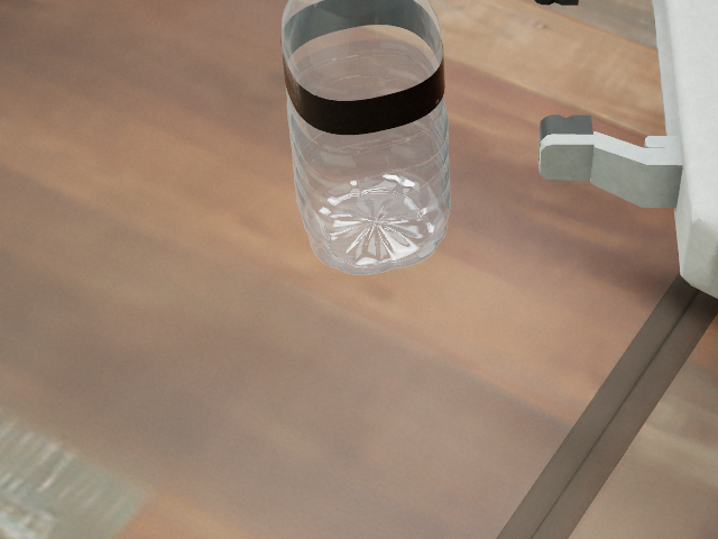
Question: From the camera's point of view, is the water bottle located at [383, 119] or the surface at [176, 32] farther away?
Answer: the surface at [176, 32]

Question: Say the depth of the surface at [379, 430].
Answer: 659 millimeters

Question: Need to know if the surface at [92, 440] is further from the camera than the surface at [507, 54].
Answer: no

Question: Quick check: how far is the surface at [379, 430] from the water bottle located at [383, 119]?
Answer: 114 millimeters

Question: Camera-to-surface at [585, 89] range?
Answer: 774 millimeters

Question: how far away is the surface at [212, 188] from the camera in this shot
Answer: 747 millimeters

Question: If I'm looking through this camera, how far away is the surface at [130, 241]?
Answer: 729 millimeters

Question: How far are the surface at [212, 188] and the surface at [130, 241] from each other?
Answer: 43 millimeters

